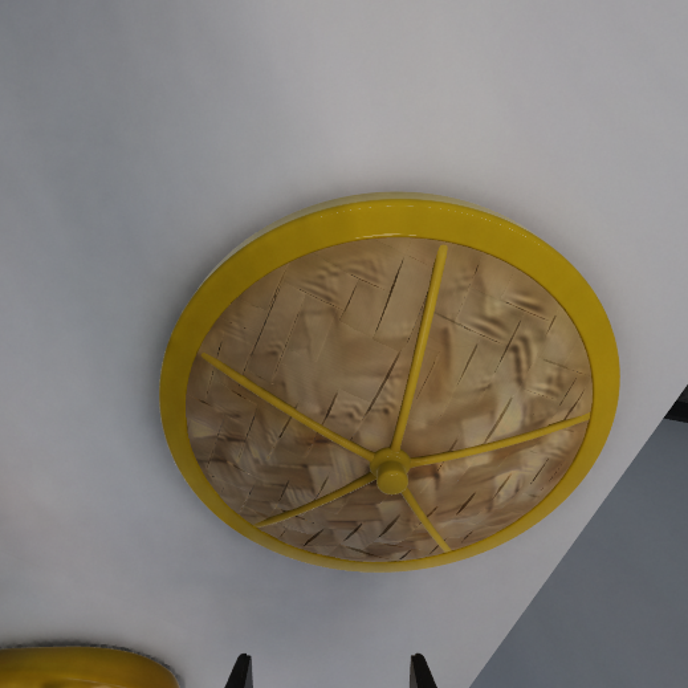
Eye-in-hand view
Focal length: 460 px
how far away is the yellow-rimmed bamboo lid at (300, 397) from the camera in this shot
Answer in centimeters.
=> 19.7
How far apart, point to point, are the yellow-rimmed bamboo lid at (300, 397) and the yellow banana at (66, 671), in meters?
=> 0.302
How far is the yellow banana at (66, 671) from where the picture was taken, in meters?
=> 0.319
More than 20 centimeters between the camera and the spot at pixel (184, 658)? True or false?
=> True
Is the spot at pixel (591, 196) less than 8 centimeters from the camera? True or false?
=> False
